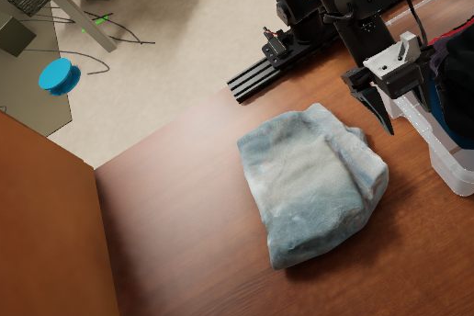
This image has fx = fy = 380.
### need width of the light blue folded garment at (291, 164)
Tell me briefly.
About 8.6 inches across.

### what depth is the light blue folded garment at (291, 164) at
Answer in a sentence.
I'd say 25.4 inches.

